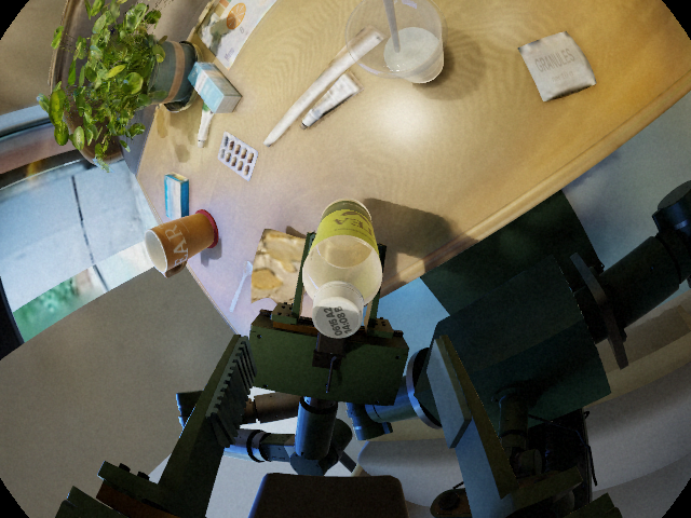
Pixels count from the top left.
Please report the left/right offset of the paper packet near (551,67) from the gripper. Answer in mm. 229 mm to the right
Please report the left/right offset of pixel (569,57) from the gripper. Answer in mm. 250 mm to the right
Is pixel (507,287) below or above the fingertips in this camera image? above
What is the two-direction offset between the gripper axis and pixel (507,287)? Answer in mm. 289 mm to the right, then 134 mm down
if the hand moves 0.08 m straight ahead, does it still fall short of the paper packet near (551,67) yes
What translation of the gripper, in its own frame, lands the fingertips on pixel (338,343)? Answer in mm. 3 mm to the left, then 62 mm down, then 81 mm forward
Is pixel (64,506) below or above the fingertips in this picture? below
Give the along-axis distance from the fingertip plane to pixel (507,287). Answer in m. ~0.28 m
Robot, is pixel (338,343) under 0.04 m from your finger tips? no
